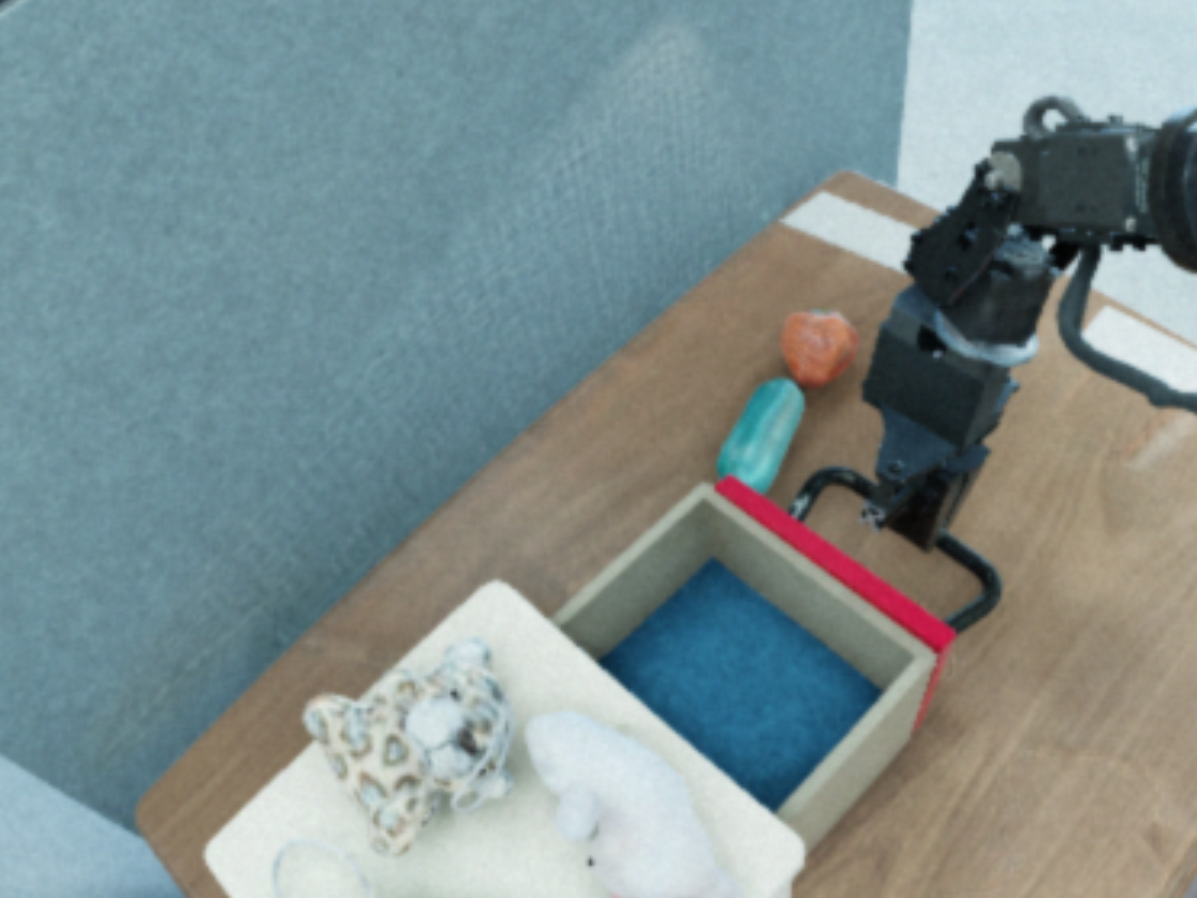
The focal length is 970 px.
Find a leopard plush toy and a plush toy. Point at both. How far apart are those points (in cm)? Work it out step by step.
Leopard plush toy: at (416, 745), depth ≈ 27.6 cm
Plush toy: at (654, 841), depth ≈ 25.9 cm
Difference in the image plane ≈ 7.6 cm
Depth difference = 27.6 − 25.9 = 1.7 cm
Total distance = √(difference in the image plane² + depth difference²) = √(7.6² + 1.7²) = 7.8 cm
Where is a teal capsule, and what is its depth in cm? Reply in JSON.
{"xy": [757, 465], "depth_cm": 46.2}
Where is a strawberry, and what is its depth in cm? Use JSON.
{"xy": [818, 336], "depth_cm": 48.9}
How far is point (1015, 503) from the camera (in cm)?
47.1
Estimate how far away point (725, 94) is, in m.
0.497
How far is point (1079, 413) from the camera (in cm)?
50.1
